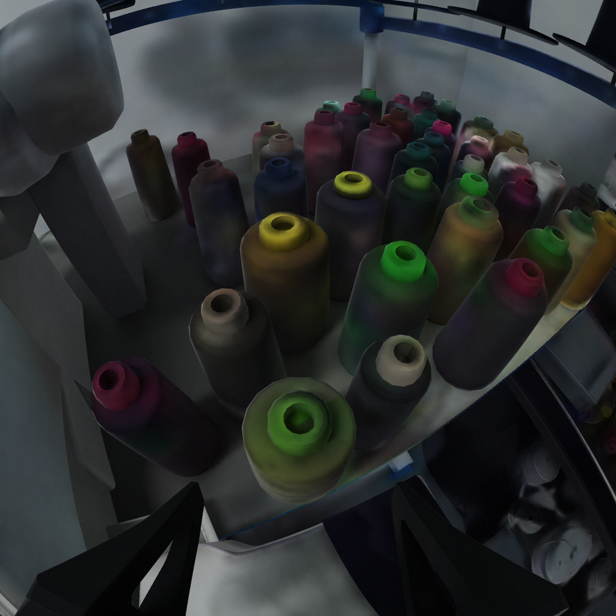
Query: Estimate depth: the thread spool at (219, 206).
A: 27.6 inches B: 10.3 inches C: 16.8 inches D: 6.3 inches
Result: B: 10.3 inches
Query: distance from camera to pixel (540, 221)?
A: 9.2 inches B: 13.4 inches
Result: B: 13.4 inches
Query: does pixel (104, 277) exceed 22 inches in distance from the camera
A: Yes B: No
Result: B: No
Query: I'm trying to figure out if pixel (208, 306) or the thread cone at (321, 425) is closer to the camera. Which?
A: the thread cone at (321, 425) B: pixel (208, 306)
Result: A: the thread cone at (321, 425)
Query: Where along the depth axis is pixel (258, 189), counting from the camera?
A: 16.5 inches B: 26.7 inches C: 10.2 inches D: 43.2 inches
Result: C: 10.2 inches
Query: Which is closest to the camera between pixel (91, 53) and pixel (505, 465)?
A: pixel (91, 53) B: pixel (505, 465)
Result: A: pixel (91, 53)
Query: What is the distance between the camera and pixel (393, 211)?
A: 17.2 inches B: 27.2 inches C: 10.8 inches
Result: C: 10.8 inches
